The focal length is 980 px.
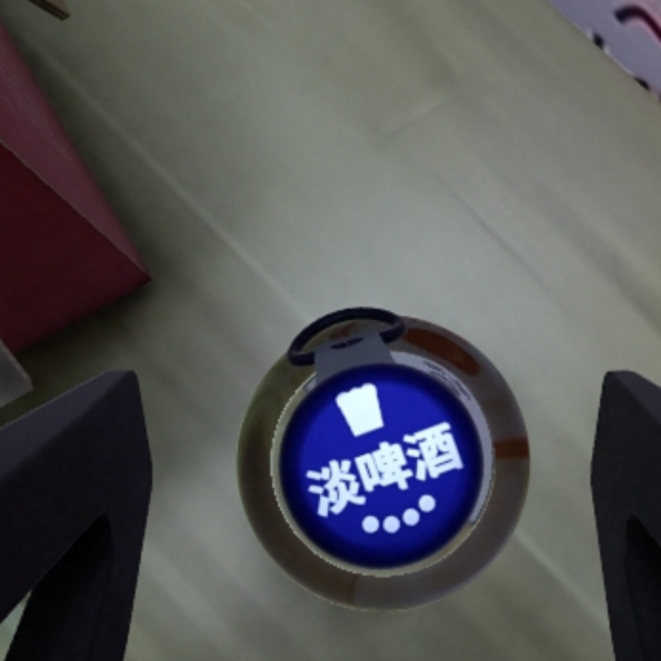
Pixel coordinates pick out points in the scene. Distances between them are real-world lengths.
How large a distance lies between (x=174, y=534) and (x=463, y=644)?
10.9 cm

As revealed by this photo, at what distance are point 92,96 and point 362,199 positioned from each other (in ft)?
0.359

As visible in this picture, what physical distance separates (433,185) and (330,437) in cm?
24.3

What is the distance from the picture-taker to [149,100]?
37.3cm

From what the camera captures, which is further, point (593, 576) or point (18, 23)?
point (18, 23)

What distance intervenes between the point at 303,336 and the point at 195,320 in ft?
0.697

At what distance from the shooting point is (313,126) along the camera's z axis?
368 mm

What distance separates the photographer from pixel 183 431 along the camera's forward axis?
35.6 centimetres

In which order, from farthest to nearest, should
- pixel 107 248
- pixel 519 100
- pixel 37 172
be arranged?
pixel 519 100 → pixel 107 248 → pixel 37 172

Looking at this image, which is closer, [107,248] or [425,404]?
[425,404]

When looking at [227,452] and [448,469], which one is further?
[227,452]

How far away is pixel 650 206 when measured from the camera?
1.170 feet

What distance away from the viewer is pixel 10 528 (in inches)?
2.67

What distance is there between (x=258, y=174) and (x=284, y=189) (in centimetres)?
1.2

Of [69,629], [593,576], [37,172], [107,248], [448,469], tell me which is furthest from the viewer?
[593,576]

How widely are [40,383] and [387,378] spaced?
0.254 m

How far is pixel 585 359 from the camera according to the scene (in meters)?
0.351

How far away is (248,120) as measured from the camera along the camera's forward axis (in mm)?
369

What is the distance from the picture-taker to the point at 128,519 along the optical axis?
0.095 m

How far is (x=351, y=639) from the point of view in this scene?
344mm

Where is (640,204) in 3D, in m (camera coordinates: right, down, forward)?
(0.115, -0.047, 0.357)

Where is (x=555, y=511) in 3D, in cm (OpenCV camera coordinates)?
(8.0, 6.4, 34.5)

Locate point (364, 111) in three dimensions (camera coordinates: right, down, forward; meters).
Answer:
(0.013, -0.082, 0.367)
